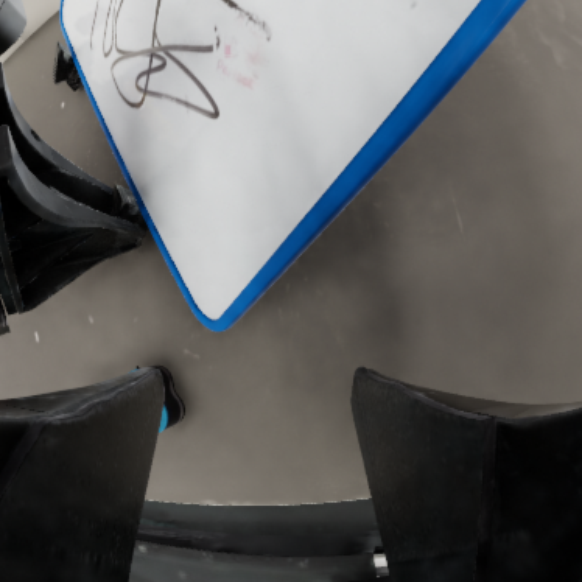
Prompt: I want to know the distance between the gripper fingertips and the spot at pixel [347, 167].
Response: approx 62 mm

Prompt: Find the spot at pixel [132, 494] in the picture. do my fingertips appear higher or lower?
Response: higher

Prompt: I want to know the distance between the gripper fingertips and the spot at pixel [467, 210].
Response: approx 127 mm

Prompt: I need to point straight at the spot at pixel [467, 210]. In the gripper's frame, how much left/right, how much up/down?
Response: right by 101 mm, up by 16 mm

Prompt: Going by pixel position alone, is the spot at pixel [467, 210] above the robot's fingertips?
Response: yes

